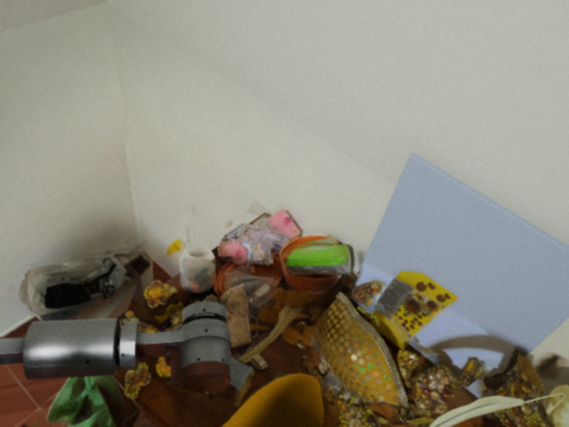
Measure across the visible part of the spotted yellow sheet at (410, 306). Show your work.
Actual span ≈ 10.8 cm
Edges: (389, 284), (425, 322)
Span in pixels = √((425 - 389)² + (322 - 284)²) = 52 px
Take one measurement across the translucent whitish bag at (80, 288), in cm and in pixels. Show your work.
Actual span ≈ 35.7 cm
Edges: (19, 291), (135, 287)
Span in pixels = √((135 - 19)² + (291 - 287)²) = 116 px
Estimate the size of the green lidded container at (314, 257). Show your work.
Actual span ≈ 15.1 cm
Edges: (282, 259), (351, 259)
Span in pixels = 351 - 282 = 69 px
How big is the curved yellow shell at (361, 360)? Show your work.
Actual span ≈ 22.1 cm
Edges: (323, 314), (400, 406)
Span in pixels = √((400 - 323)² + (406 - 314)²) = 120 px
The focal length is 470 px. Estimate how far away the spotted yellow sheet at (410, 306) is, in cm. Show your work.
Distance from the camera = focal length · actual span / span in pixels = 470 · 10.8 / 52 = 97.6 cm
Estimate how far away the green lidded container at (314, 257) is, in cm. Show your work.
Distance from the camera = focal length · actual span / span in pixels = 470 · 15.1 / 69 = 102.9 cm
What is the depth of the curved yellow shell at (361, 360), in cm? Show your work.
Distance from the camera = focal length · actual span / span in pixels = 470 · 22.1 / 120 = 86.6 cm
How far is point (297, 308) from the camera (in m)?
1.060
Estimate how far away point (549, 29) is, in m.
0.617
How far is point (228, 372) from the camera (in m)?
0.611
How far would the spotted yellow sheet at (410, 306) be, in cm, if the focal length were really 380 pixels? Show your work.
Distance from the camera = focal length · actual span / span in pixels = 380 · 10.8 / 52 = 78.9 cm
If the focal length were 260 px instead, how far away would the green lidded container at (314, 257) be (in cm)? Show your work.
Distance from the camera = focal length · actual span / span in pixels = 260 · 15.1 / 69 = 56.9 cm
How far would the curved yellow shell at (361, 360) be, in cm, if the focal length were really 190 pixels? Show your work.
Distance from the camera = focal length · actual span / span in pixels = 190 · 22.1 / 120 = 35.0 cm
